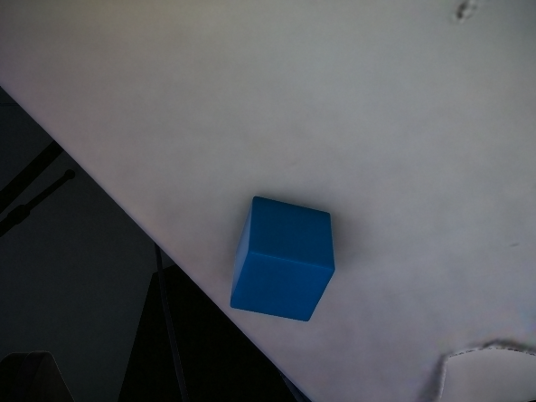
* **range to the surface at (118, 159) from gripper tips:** 22.6 cm.
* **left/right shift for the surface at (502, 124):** 11.3 cm to the right.
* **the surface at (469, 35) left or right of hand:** Right.
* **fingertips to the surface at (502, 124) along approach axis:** 18.3 cm.
